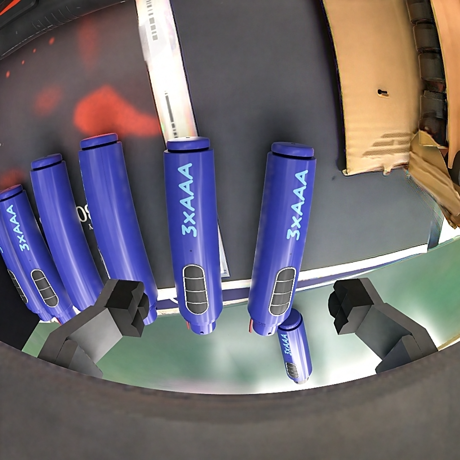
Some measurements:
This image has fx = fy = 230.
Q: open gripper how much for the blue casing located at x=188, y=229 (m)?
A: 0.034
